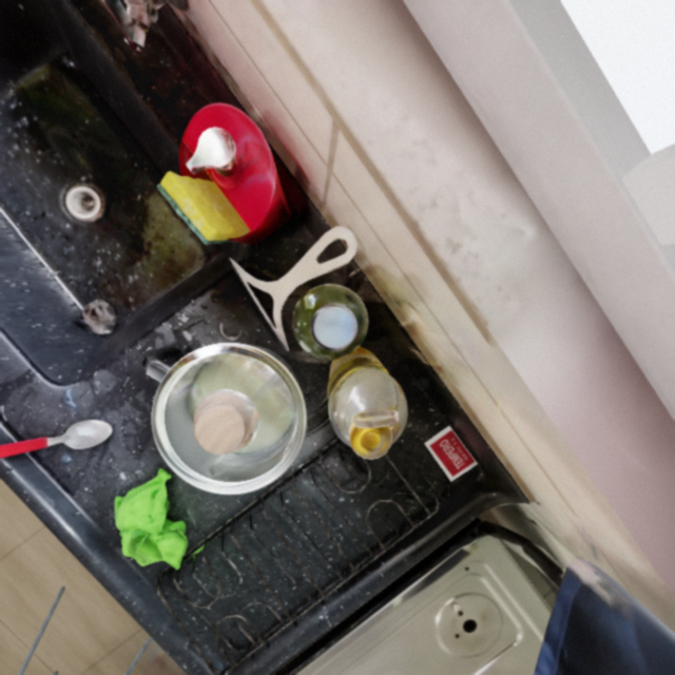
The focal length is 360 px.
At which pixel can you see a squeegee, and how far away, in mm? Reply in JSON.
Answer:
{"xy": [296, 274], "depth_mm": 430}

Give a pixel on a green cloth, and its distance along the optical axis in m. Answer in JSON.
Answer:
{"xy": [148, 520], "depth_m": 0.481}

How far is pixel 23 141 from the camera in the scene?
57.9 cm

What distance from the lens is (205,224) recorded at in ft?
1.25

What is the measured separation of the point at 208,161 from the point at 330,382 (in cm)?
24.2

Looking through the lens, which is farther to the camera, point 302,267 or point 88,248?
point 88,248

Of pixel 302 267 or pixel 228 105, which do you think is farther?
pixel 302 267

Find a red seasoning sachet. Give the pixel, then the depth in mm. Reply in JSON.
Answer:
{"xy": [458, 465], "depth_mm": 557}

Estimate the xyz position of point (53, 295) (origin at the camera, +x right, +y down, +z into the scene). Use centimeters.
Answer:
(-46.3, -6.8, 57.9)

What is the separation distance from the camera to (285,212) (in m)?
0.47

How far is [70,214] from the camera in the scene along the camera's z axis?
0.60m

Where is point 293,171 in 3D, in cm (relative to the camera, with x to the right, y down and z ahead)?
(-5.4, -20.3, 43.4)

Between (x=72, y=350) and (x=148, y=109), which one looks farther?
(x=72, y=350)

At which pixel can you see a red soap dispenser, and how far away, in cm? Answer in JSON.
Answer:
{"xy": [225, 159], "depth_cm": 31.1}

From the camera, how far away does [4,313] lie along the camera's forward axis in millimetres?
509

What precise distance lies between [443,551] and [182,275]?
2.098ft

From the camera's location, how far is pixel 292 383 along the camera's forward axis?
40.7 centimetres

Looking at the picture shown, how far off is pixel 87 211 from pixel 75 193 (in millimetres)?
30

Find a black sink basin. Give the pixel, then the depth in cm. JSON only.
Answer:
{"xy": [40, 289], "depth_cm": 56.8}

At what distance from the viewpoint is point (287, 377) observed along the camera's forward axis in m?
0.41

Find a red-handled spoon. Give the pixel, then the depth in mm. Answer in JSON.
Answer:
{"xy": [99, 431], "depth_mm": 519}

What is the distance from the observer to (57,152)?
23.05 inches

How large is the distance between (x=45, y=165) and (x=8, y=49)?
161 mm
